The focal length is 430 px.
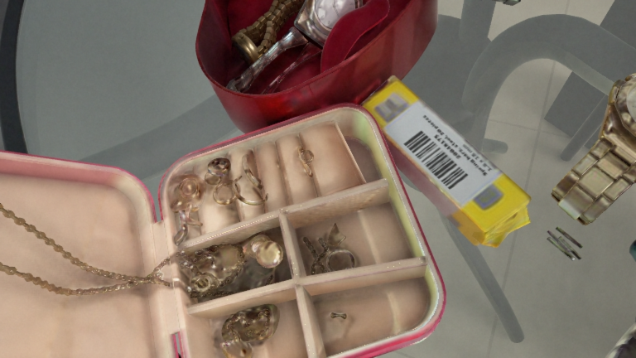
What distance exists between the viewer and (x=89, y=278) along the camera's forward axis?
17.7 centimetres

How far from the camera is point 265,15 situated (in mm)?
242

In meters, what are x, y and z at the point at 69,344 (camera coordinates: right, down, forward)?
(-0.092, 0.061, 0.160)

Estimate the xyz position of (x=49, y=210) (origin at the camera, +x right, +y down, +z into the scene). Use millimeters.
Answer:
(-112, 13, 180)

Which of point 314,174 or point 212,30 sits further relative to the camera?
point 212,30

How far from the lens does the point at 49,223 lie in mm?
177

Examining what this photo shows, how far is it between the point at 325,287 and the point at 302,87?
8.9 centimetres

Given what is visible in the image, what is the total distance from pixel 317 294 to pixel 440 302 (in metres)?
0.058

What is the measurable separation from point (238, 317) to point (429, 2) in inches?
7.03

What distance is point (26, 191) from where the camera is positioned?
0.178m

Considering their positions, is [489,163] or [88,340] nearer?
[88,340]

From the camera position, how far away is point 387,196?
8.01 inches

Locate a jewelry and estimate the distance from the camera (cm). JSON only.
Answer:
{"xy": [244, 320], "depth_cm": 18.9}

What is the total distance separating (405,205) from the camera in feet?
0.593

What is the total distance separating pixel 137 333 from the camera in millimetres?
179

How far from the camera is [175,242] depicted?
19.3cm

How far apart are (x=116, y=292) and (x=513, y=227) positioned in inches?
6.74

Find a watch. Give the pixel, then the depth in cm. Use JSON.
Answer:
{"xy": [295, 41], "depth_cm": 23.3}

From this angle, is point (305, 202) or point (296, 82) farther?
point (296, 82)

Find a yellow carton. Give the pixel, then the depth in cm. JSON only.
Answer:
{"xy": [402, 123], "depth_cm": 20.4}

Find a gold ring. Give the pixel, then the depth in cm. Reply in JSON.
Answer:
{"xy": [212, 180], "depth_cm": 20.4}
